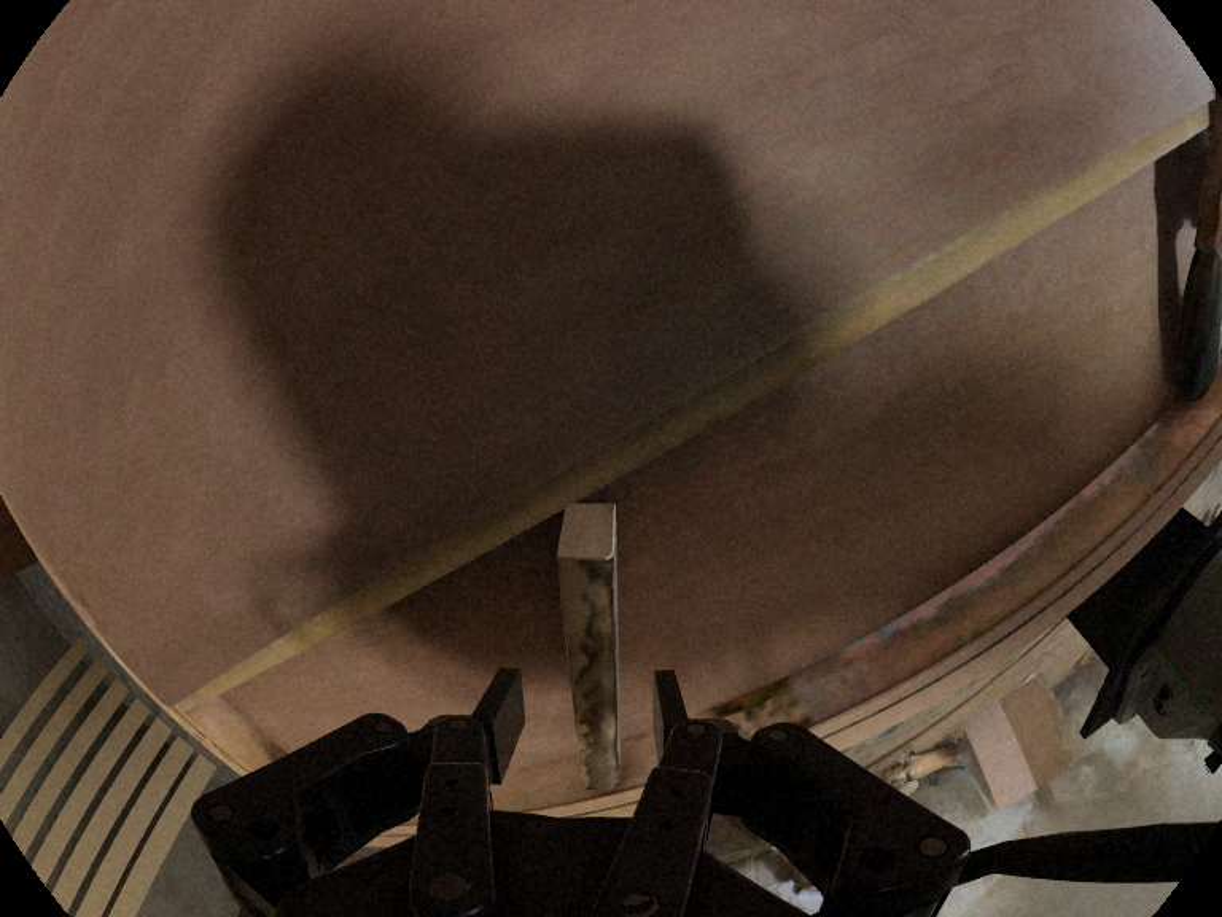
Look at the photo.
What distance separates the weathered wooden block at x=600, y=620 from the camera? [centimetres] Approx. 16.5 centimetres.
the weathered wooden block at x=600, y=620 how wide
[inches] Approx. 0.8 inches.
